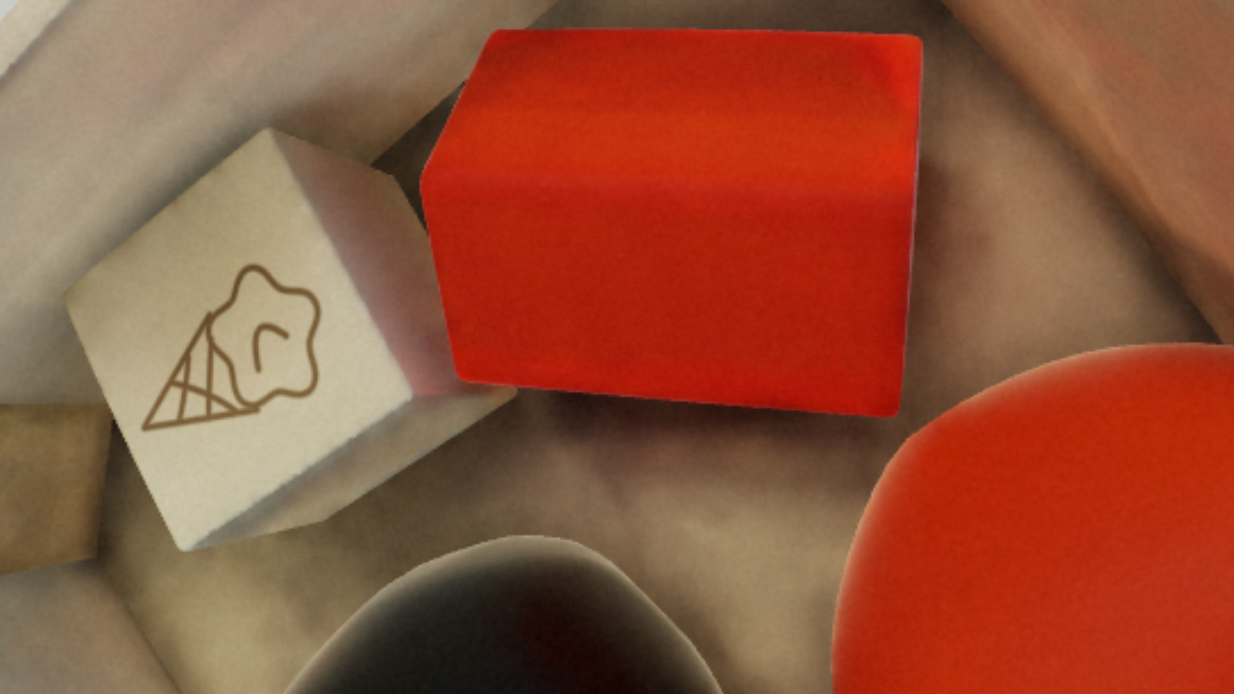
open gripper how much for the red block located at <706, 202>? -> 40 millimeters wide.
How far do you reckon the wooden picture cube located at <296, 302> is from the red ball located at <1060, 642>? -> Just about 70 millimeters.
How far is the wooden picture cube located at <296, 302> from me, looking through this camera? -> 102 millimeters from the camera.
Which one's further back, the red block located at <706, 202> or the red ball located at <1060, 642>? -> The more distant is the red block.
